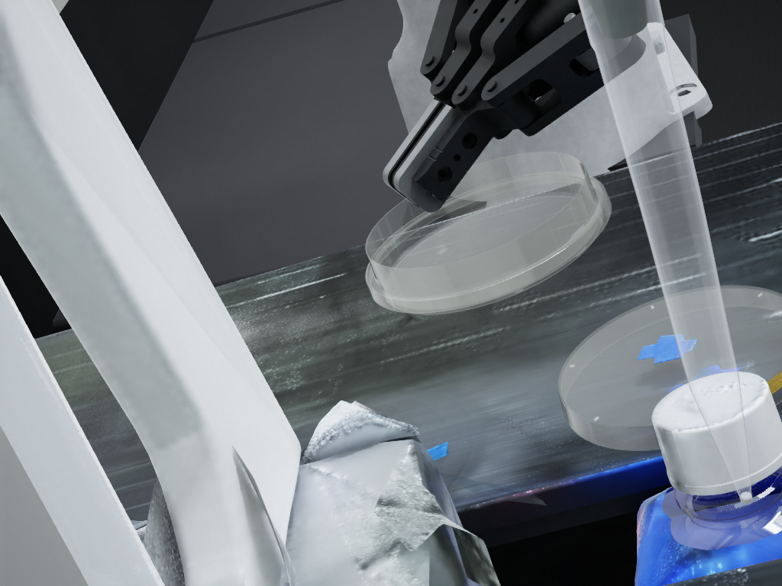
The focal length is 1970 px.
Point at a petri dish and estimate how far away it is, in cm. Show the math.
Location: (471, 267)
Endpoints: (369, 291), (597, 180)
Size in the image = sqrt((597 - 369)^2 + (291 - 180)^2) = 254 px
True size ≈ 9.3 cm
Distance from the camera = focal length * true size / size in the image = 1970 * 9.3 / 254 = 72.1 cm
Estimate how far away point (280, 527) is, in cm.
49.4
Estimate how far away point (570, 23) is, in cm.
71.5
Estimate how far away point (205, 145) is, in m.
1.72
